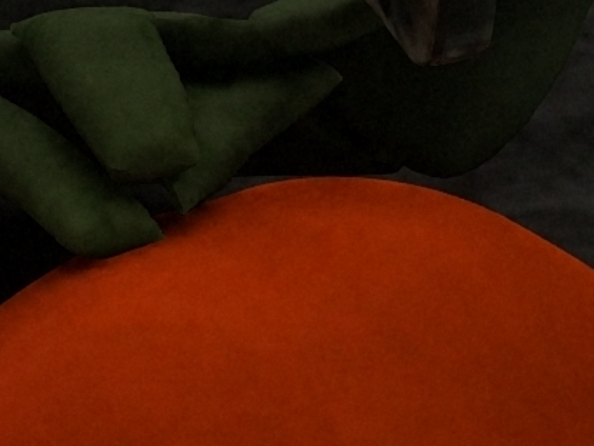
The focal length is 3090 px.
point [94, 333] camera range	283 millimeters.
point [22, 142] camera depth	313 millimeters.
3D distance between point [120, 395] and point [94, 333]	9 millimeters.
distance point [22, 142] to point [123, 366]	42 millimeters.
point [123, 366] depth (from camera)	279 millimeters.
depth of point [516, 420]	278 millimeters.
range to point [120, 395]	277 millimeters.
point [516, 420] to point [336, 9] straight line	70 millimeters.
